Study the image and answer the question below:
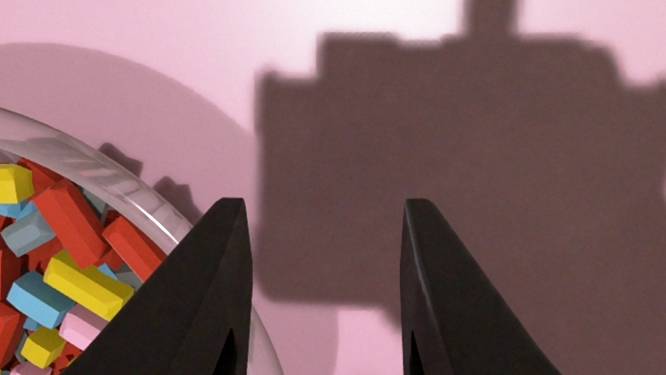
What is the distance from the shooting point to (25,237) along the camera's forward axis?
18.6 centimetres

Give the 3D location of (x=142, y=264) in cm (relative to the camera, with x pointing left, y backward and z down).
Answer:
(4.7, -18.1, 1.9)

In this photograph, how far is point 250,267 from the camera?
0.296ft

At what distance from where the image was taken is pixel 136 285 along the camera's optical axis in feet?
0.64

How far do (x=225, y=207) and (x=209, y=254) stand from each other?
11mm

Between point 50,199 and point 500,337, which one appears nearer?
point 500,337

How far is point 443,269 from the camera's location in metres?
0.07

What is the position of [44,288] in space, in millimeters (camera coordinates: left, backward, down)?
(77, -196, 27)

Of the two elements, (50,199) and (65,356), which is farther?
(65,356)

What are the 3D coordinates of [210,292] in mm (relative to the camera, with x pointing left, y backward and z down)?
(11, -65, 9)

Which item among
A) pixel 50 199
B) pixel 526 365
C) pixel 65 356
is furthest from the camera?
pixel 65 356

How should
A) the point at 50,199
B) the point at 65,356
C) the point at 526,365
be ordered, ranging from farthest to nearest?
the point at 65,356
the point at 50,199
the point at 526,365

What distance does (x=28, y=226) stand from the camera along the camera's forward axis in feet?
0.60

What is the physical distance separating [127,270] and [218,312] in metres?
0.13

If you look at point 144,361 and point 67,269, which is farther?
point 67,269

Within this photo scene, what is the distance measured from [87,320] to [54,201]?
0.115 feet

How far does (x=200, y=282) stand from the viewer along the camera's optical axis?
0.07m

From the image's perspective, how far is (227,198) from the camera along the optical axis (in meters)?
0.08

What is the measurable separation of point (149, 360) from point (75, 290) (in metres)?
0.14

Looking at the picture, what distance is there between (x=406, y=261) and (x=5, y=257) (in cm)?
14.4

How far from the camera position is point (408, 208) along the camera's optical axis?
80 millimetres

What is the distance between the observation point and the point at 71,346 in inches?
8.07
